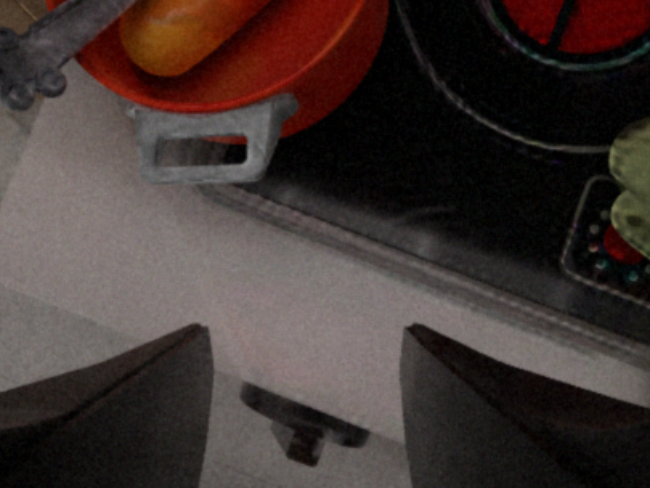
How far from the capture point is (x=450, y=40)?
0.771ft

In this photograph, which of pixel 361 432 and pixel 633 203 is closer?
pixel 633 203

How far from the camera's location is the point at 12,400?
7.1 centimetres

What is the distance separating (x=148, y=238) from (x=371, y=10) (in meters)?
0.09

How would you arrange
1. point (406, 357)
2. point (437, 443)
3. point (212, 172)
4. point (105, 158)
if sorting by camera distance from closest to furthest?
point (437, 443) → point (406, 357) → point (212, 172) → point (105, 158)

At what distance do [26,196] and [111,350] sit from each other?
536 millimetres

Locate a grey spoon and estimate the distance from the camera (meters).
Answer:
(61,28), 0.194 meters

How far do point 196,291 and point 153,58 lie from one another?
2.59 inches

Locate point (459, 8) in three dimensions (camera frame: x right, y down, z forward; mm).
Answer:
(38, -67, 236)

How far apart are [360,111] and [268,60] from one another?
0.03 metres

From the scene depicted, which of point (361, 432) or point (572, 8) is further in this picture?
point (361, 432)

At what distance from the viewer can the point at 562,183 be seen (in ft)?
0.76

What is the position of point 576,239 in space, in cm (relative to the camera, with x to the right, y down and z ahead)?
(7.0, -0.1, 23.0)

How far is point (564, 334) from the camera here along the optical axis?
0.23 metres

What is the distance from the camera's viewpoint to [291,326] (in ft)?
0.77

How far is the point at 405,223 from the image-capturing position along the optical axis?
23.1cm

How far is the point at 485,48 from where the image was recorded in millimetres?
235

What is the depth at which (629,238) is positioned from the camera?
21.7cm
